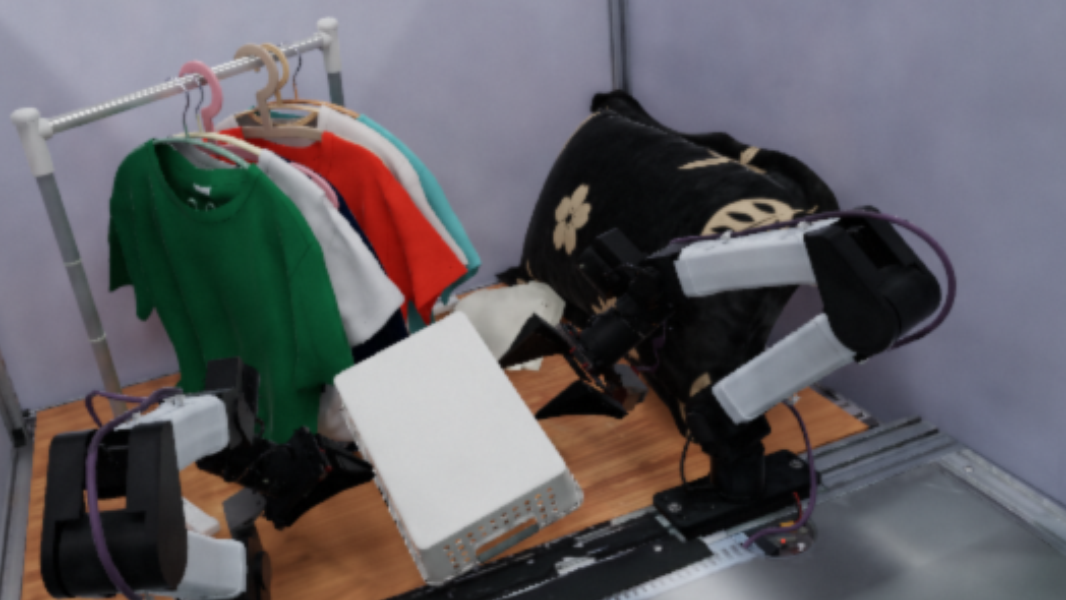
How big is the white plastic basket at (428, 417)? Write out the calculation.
Real size ≈ 29.1 cm
Edge pixels: (397, 341), (510, 548)
Size in pixels = √((510 - 397)² + (548 - 341)²) = 236 px
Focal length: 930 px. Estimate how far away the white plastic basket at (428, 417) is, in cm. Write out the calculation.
Depth = focal length × real size / size in pixels = 930 × 29.1 / 236 = 114.7 cm
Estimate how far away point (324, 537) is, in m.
1.187
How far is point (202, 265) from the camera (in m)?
1.318
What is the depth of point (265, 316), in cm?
125.7
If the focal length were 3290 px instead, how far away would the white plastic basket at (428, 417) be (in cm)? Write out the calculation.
Depth = focal length × real size / size in pixels = 3290 × 29.1 / 236 = 405.7 cm
